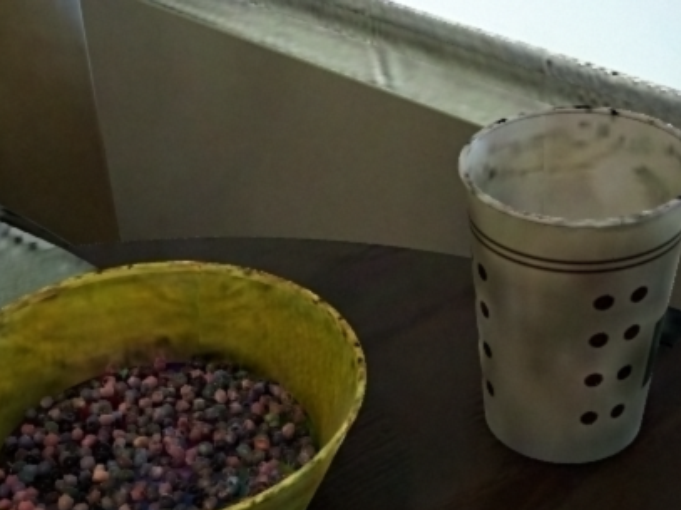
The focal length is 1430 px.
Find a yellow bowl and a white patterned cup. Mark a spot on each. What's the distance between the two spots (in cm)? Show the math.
Yellow bowl: at (161, 320), depth ≈ 62.9 cm
White patterned cup: at (578, 260), depth ≈ 51.8 cm
Offset in the image plane ≈ 15.1 cm
Depth offset = 62.9 - 51.8 = 11.1 cm
Distance = √(offset in the image plane² + depth offset²) = √(15.1² + 11.1²) = 18.7 cm
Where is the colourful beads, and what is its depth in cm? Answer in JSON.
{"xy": [104, 400], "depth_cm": 61.0}
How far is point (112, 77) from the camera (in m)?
1.735
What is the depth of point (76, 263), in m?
0.754
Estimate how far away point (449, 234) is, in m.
1.370
